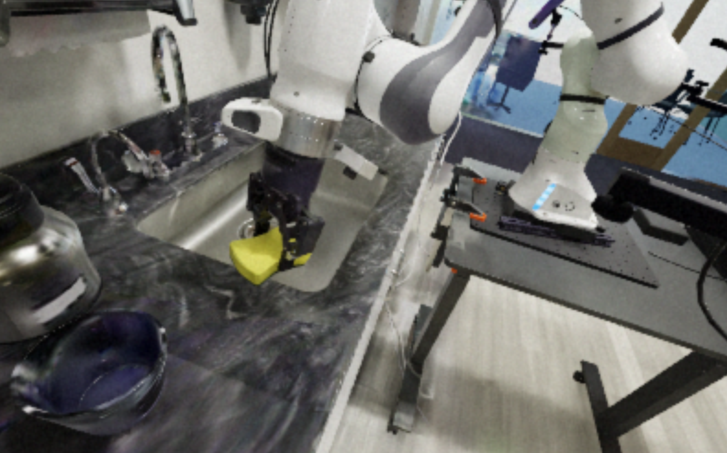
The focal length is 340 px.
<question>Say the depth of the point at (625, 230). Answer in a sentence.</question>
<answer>Its depth is about 94.5 centimetres.</answer>
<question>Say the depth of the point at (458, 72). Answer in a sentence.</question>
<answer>Its depth is about 36.5 centimetres.</answer>
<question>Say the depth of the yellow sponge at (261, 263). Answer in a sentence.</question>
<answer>Its depth is about 46.1 centimetres.</answer>
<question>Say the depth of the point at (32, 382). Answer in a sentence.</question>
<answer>Its depth is about 32.6 centimetres.</answer>
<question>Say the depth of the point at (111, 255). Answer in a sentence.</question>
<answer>Its depth is about 56.3 centimetres.</answer>
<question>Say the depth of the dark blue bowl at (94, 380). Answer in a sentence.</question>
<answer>Its depth is about 39.9 centimetres.</answer>
